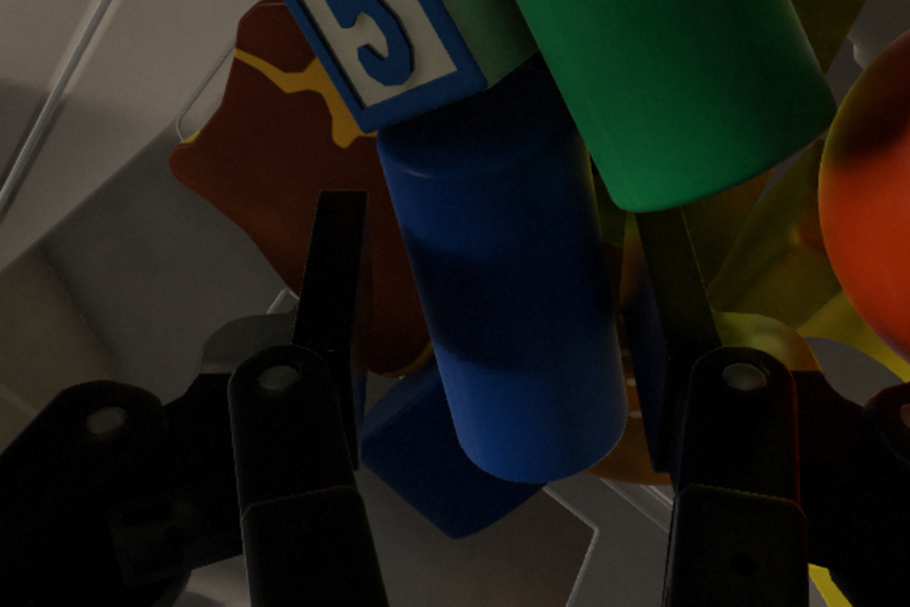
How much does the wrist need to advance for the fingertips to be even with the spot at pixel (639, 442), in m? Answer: That'd be 0.010 m.
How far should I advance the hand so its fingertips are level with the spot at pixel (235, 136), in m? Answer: 0.036 m in the pointing direction.
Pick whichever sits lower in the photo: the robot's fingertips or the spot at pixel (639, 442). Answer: The spot at pixel (639, 442) is lower in the photo.
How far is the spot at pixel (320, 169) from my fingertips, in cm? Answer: About 4.0 cm.
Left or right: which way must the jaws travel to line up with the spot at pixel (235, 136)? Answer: Should be left.
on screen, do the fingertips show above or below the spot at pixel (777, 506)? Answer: The fingertips appear above the spot at pixel (777, 506) in the shot.
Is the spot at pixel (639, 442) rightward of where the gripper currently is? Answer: Yes.
